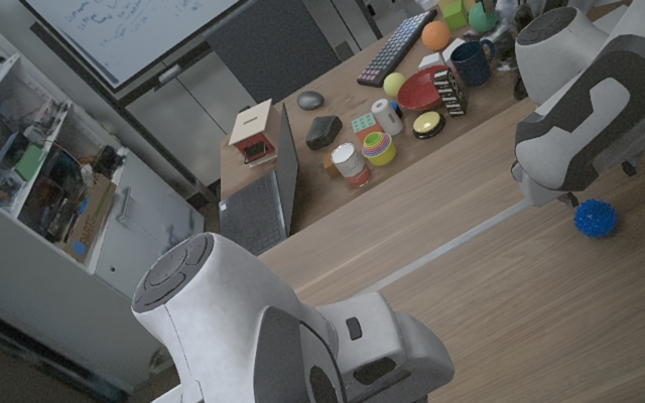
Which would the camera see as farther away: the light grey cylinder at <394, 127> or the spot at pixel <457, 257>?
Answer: the light grey cylinder at <394, 127>
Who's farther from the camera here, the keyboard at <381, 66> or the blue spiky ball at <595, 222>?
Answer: the keyboard
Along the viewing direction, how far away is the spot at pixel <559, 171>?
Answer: around 22.2 inches
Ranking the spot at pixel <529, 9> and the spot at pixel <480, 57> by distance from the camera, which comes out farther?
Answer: the spot at pixel <480, 57>
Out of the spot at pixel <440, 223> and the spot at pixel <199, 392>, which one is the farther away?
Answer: the spot at pixel <440, 223>
